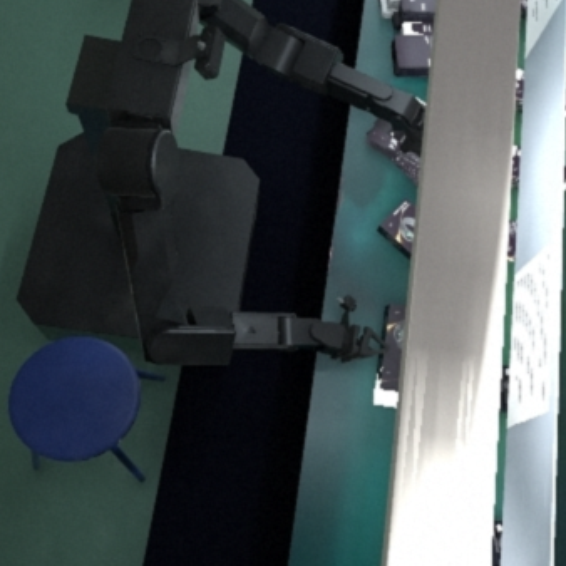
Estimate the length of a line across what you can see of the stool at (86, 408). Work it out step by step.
Real size ≈ 30.5 cm
Edge pixels: (10, 393), (135, 418)
Size in pixels = √((135 - 10)² + (418 - 393)²) = 127 px
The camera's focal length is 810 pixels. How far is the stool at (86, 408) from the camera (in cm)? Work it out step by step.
Distance = focal length · real size / size in pixels = 810 · 30.5 / 127 = 194.5 cm
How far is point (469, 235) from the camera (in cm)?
86.7
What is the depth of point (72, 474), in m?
2.38
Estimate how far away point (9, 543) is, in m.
2.29
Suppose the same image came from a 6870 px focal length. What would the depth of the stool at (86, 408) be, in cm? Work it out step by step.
Distance = focal length · real size / size in pixels = 6870 · 30.5 / 127 = 1649.9 cm
